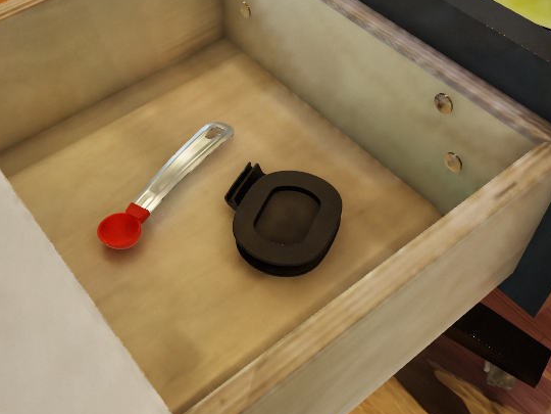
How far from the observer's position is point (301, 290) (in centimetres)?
33.0

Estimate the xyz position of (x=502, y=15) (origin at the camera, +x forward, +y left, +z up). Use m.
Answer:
(0.283, -0.102, 0.086)

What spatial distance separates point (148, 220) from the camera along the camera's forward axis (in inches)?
14.16

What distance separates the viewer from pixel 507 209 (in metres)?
0.260

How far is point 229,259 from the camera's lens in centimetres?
34.3

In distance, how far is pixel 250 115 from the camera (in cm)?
41.0

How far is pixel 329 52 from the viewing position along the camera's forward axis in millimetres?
364

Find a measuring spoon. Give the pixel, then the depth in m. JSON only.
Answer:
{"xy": [111, 231], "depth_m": 0.349}

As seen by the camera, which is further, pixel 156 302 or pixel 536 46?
pixel 156 302

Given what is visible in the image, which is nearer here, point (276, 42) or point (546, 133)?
point (546, 133)

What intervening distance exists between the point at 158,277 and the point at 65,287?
7.09 inches

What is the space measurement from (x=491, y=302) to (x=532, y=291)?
34.51 inches

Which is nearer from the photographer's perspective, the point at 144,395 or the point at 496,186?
the point at 144,395

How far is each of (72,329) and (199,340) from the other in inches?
6.61

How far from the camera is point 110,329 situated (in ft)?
0.492

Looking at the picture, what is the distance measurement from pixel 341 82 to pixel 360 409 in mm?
811

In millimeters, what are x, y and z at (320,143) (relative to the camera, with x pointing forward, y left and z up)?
(393, -28, 40)

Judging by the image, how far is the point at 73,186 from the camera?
376 mm

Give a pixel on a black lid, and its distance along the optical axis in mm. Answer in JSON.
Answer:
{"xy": [291, 229], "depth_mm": 339}
